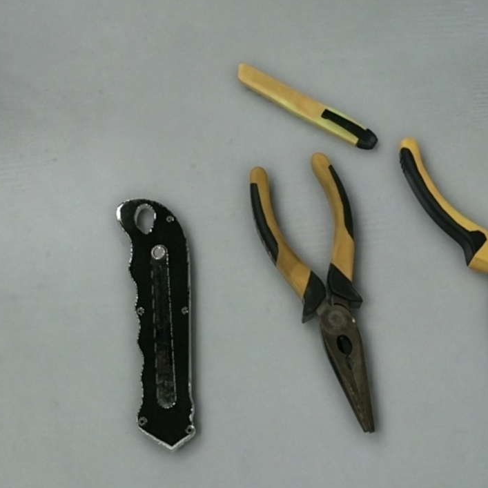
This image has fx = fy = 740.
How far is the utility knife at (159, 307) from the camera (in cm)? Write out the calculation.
Real size ≈ 14.0 cm
Edges: (149, 199), (173, 451)
Apparent size = √((173 - 149)² + (451 - 199)²) = 253 px
Depth = focal length × real size / apparent size = 740 × 14.0 / 253 = 40.9 cm
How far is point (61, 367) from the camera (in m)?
0.40
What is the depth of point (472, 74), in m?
0.50
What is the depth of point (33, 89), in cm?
49.1
